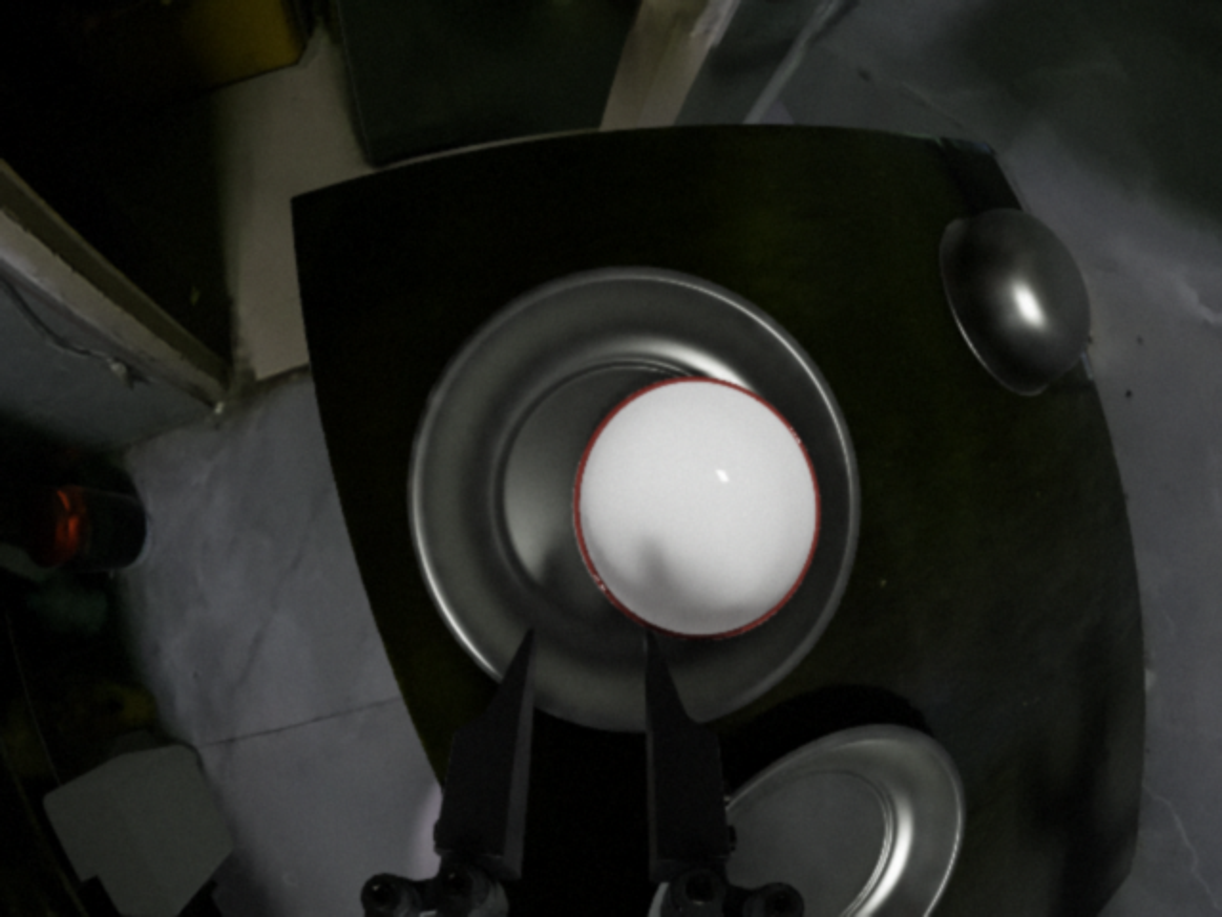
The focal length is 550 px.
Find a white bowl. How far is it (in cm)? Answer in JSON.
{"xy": [730, 474], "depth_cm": 20.8}
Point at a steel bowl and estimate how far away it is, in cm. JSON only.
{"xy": [1032, 314], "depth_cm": 23.2}
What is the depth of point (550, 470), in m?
0.205
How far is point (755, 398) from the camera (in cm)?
18.6
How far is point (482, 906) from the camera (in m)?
0.067
